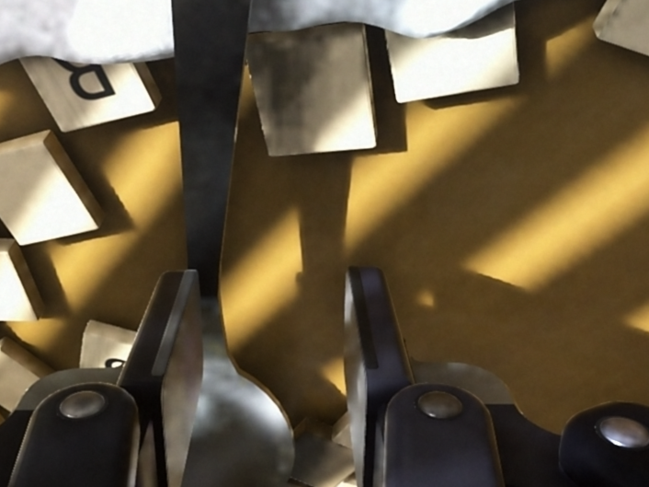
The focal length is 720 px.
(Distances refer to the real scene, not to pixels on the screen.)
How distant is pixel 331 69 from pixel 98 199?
0.054m

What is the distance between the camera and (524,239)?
13.2 cm

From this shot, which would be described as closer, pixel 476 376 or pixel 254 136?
pixel 476 376

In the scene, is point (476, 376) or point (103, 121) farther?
point (103, 121)

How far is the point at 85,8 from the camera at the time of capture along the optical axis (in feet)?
0.323

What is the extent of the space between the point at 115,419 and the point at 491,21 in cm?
7.2

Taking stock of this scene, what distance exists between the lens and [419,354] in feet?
0.508

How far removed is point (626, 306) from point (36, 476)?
11.2 centimetres

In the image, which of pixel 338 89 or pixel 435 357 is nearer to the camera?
pixel 338 89

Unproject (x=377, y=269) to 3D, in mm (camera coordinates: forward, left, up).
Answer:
(120, -9, -4)

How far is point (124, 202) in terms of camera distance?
5.30 inches

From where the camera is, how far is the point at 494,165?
122 millimetres

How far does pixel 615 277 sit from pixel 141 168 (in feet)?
0.294

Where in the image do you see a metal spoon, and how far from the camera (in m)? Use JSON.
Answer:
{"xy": [210, 63], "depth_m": 0.100}

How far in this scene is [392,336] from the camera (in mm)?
100

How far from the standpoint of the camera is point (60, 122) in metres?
0.118

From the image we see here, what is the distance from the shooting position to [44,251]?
0.145 metres

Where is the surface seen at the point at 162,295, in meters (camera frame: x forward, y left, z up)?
(0.111, 0.025, -0.008)
